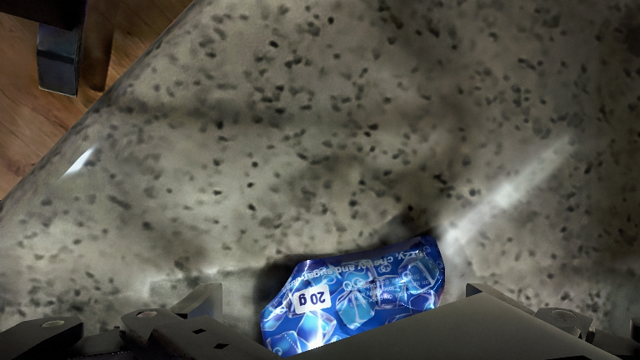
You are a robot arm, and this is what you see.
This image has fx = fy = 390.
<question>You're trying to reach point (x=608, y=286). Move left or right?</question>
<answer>right</answer>
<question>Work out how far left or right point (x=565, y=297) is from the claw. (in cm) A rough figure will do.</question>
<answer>10 centimetres to the right</answer>
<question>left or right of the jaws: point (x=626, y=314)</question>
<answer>right</answer>
